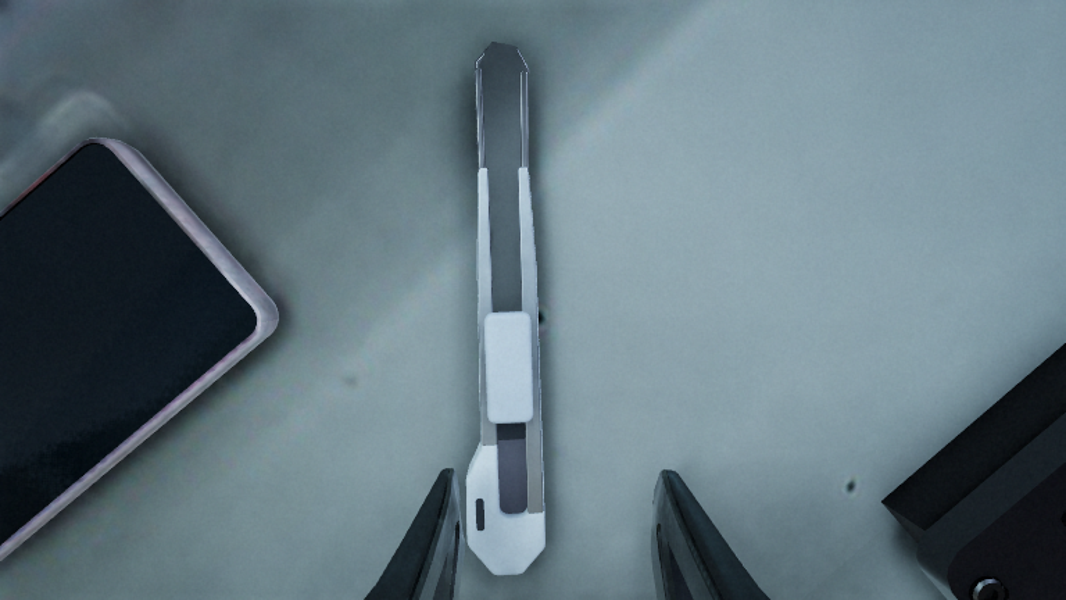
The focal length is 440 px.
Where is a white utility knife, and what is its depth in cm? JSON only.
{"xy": [494, 524], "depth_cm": 14.0}
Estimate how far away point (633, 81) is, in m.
0.140
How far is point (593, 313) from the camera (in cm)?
14.7
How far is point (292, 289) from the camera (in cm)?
14.2
